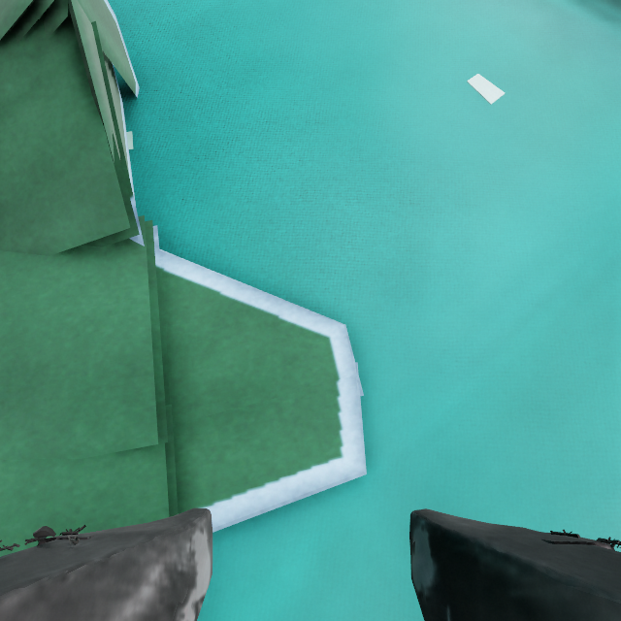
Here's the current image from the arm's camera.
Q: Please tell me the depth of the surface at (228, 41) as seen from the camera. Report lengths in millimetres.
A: Looking through the camera, the surface at (228, 41) is about 236 millimetres away.
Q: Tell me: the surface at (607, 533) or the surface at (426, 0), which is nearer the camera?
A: For the surface at (607, 533) versus the surface at (426, 0), closer to the camera is the surface at (607, 533).
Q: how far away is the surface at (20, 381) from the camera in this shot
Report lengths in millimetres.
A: In camera coordinates, the surface at (20, 381) has a depth of 143 millimetres.
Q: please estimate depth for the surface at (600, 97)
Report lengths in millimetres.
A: Relative to the camera, the surface at (600, 97) sits at a depth of 219 millimetres.
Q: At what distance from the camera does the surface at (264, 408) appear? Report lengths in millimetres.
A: Looking through the camera, the surface at (264, 408) is about 151 millimetres away.
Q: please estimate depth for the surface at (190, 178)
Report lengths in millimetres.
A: The surface at (190, 178) appears at a camera distance of 198 millimetres.
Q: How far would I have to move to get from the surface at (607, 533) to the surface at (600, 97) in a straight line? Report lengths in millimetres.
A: The estimated distance from the surface at (600, 97) to the surface at (607, 533) is 208 millimetres.
